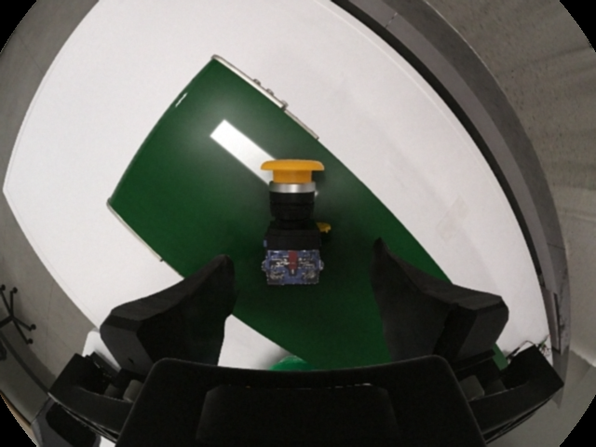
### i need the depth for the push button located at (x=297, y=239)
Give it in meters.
0.136 m.

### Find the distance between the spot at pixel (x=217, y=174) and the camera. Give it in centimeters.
15.6 cm.

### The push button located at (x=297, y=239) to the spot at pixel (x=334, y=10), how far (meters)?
0.263 m.

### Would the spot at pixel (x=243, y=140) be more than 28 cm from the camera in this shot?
No.

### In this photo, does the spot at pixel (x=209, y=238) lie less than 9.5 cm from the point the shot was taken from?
No.

